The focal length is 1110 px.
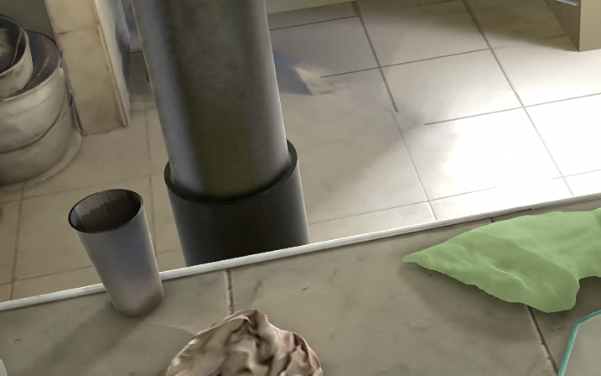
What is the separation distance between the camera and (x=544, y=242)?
1008 mm

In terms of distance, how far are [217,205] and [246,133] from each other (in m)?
0.093

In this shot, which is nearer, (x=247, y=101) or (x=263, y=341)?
(x=263, y=341)

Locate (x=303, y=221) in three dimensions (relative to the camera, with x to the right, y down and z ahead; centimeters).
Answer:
(0.3, 4.1, 135.0)

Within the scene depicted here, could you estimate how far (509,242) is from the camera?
1008mm

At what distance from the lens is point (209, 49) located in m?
1.158

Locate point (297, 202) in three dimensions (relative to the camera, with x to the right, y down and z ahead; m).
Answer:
(-0.004, 0.018, 1.323)

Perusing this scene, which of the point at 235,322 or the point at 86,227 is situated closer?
the point at 235,322

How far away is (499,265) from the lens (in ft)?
3.256

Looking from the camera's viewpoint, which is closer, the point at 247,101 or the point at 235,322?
the point at 235,322

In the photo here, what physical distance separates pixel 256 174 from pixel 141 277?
292 mm

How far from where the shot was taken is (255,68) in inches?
47.17

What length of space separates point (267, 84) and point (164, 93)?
4.40 inches

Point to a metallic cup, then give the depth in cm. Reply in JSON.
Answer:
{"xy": [117, 234], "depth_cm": 96.6}

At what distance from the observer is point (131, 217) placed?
1022 mm

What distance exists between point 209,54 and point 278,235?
0.253 m

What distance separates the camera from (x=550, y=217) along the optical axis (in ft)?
3.439

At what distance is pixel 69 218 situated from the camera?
0.984 meters
